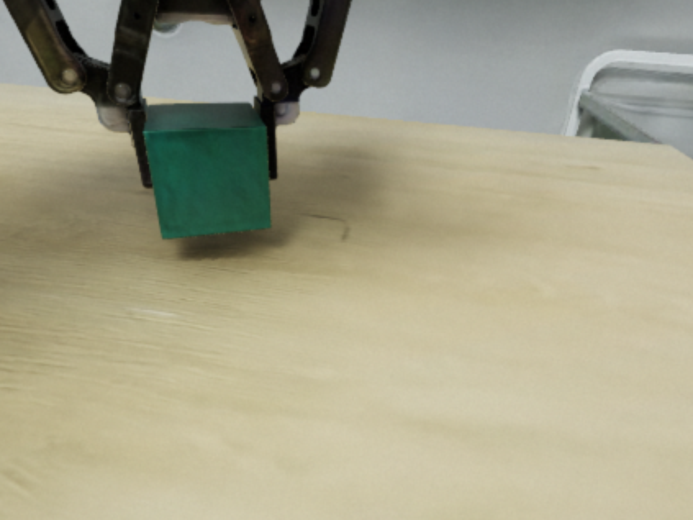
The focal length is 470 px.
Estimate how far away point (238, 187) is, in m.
0.21
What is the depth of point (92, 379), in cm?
15.6
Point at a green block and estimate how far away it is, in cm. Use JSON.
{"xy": [184, 155], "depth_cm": 19.7}
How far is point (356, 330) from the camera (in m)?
0.19
